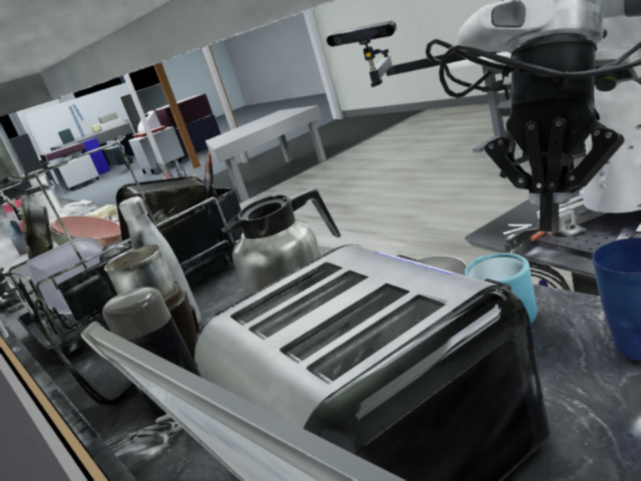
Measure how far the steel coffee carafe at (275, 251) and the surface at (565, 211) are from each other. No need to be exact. 64 centimeters
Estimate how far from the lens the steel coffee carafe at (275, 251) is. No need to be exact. 98 centimeters
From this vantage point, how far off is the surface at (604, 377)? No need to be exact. 62 centimeters
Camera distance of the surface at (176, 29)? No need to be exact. 62 centimeters
